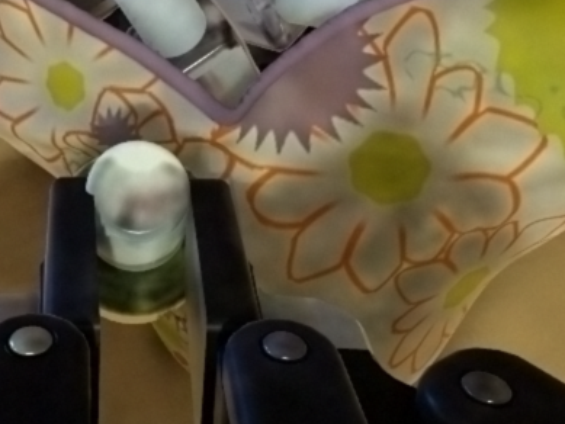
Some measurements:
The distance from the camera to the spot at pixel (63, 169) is 220 mm.
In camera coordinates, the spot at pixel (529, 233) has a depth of 232 mm.
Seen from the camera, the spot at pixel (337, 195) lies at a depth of 199 mm.
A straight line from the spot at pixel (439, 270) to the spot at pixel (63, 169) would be 99 mm long.
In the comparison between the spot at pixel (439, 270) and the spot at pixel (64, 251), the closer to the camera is the spot at pixel (64, 251).
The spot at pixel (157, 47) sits 208 mm from the camera.
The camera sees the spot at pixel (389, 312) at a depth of 223 mm.
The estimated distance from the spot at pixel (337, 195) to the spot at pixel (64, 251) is 102 mm.
